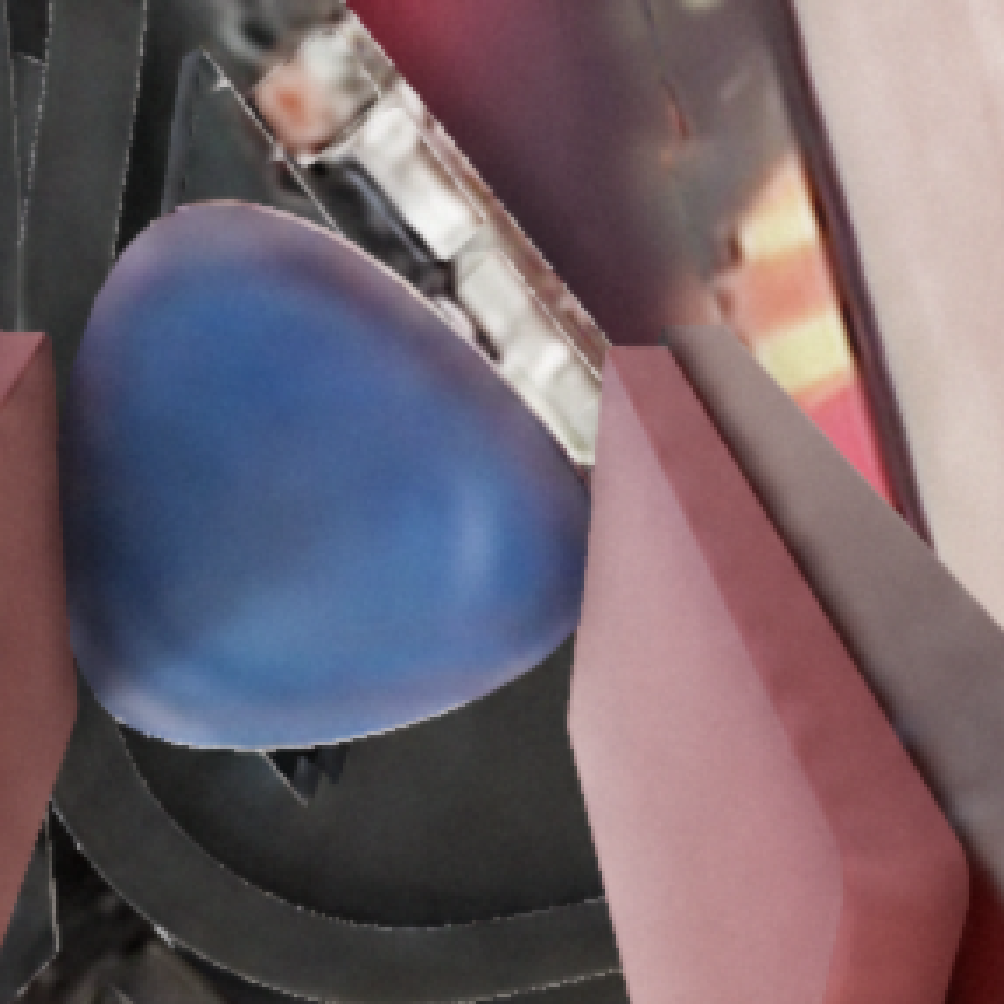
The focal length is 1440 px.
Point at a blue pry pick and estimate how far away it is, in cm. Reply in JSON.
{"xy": [208, 522], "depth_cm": 7.7}
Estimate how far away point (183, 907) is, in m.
0.142
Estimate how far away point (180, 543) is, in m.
0.077
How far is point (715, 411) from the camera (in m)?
0.063
